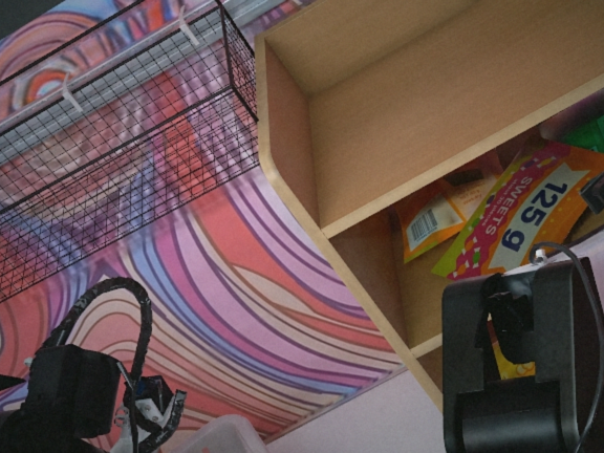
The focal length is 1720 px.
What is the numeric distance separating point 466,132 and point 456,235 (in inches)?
7.85

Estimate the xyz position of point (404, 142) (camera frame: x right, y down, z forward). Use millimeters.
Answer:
(87, -72, 1474)

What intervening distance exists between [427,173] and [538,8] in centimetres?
20.8

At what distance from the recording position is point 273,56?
5.239 ft

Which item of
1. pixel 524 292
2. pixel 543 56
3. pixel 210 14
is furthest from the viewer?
pixel 210 14

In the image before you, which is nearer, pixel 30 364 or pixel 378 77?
pixel 30 364

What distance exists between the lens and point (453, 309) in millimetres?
1026

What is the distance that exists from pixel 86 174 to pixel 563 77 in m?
0.499

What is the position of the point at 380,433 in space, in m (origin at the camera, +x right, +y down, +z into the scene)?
(0.079, 0.210, 1.743)

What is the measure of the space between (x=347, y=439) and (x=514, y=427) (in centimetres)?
79.5

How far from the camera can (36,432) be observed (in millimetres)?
1358

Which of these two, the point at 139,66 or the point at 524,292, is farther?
the point at 139,66

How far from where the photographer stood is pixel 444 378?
101.9cm

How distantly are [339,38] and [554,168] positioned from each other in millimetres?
237

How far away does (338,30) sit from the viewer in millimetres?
1603

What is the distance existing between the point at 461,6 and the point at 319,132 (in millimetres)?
178

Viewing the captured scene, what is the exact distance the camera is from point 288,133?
1506 millimetres

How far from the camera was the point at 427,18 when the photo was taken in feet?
5.248

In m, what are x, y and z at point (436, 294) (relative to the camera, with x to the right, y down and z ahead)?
(0.122, 0.061, 1.553)

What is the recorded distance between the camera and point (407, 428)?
1.724 meters

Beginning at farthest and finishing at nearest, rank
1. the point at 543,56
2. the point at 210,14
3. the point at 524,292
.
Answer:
the point at 210,14, the point at 543,56, the point at 524,292

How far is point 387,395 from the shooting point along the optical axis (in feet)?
5.851

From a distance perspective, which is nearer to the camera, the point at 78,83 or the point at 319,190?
the point at 319,190
